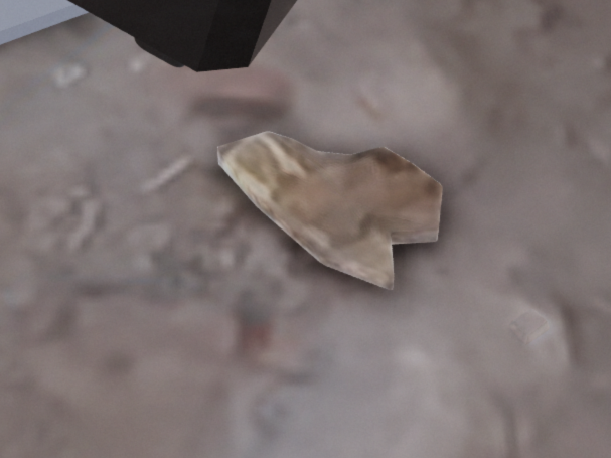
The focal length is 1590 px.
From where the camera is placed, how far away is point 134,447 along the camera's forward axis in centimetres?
37.0

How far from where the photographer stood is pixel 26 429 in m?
0.372

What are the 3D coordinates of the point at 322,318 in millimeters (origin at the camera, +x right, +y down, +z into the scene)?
(4, 22, 390)

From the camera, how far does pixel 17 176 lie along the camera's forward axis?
1.363 feet

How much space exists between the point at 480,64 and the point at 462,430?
11.5 centimetres

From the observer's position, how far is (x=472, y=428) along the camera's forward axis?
1.222 feet

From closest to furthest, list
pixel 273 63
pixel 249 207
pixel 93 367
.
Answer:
pixel 93 367 → pixel 249 207 → pixel 273 63

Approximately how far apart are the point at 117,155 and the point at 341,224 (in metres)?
0.065

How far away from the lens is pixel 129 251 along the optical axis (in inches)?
15.82

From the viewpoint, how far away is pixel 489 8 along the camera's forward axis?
0.452 meters

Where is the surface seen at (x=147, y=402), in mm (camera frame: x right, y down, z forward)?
(-37, 41, 377)

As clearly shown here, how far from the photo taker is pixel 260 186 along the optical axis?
40.6 cm

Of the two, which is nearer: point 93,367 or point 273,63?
point 93,367

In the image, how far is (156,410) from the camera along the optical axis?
375mm

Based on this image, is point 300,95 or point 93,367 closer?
point 93,367

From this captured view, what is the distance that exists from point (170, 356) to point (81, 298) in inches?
1.11

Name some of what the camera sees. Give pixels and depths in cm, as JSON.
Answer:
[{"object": "irregular brown fragment", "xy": [326, 191], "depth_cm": 40.5}]

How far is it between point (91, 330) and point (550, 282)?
114 mm
